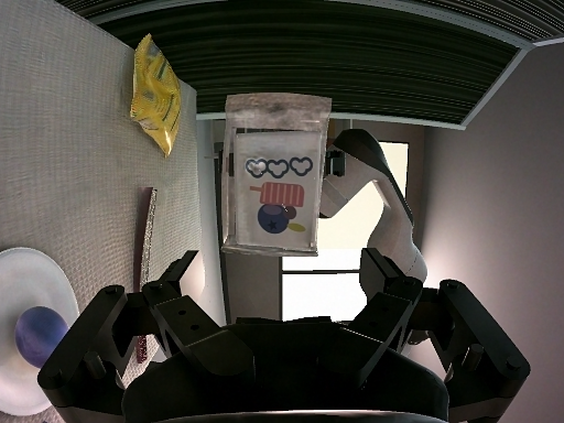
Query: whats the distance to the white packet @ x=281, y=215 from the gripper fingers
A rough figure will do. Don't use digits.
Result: ten centimetres
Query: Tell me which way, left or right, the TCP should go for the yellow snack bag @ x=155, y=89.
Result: left
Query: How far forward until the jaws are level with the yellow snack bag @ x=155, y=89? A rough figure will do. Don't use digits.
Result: thirty-two centimetres
